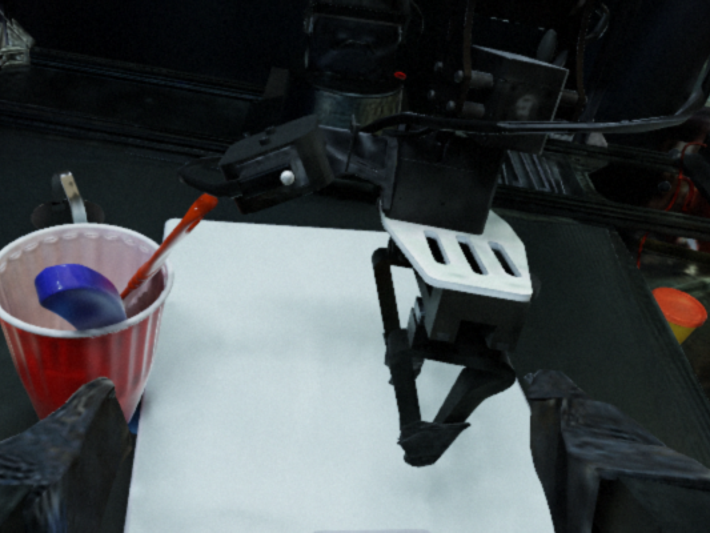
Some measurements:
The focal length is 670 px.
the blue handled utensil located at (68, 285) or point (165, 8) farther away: point (165, 8)
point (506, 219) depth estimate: 28.8 inches
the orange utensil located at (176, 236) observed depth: 12.4 inches
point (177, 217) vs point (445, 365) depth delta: 4.2 inches
